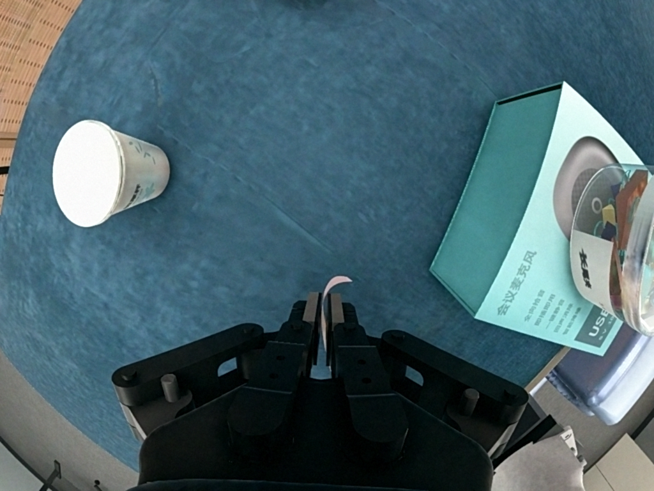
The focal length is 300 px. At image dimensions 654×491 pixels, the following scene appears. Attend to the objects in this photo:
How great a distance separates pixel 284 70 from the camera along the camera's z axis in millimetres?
213

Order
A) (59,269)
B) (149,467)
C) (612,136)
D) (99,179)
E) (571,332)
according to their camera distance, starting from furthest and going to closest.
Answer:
(59,269), (99,179), (571,332), (612,136), (149,467)

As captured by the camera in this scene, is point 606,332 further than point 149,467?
Yes

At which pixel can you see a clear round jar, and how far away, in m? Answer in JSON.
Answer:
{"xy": [617, 205], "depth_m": 0.108}

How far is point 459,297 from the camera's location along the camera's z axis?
7.56 inches

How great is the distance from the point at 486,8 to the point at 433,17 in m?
0.062

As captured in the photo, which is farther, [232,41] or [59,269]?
[59,269]

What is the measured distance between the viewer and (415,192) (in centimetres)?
23.7

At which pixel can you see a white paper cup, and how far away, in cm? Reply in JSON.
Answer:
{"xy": [138, 168], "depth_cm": 17.7}

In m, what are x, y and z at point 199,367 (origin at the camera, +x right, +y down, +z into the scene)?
(-0.040, 0.039, 0.083)

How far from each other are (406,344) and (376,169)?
0.165 meters

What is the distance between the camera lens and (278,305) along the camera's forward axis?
263mm

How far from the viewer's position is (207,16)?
19.8 cm

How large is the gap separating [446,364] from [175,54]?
0.301m

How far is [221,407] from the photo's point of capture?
65 millimetres

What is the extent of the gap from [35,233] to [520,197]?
1.637 feet

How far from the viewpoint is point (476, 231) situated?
0.199 metres

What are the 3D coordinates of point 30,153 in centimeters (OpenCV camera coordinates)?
(-36.4, -11.3, 22.4)

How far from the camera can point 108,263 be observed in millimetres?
256
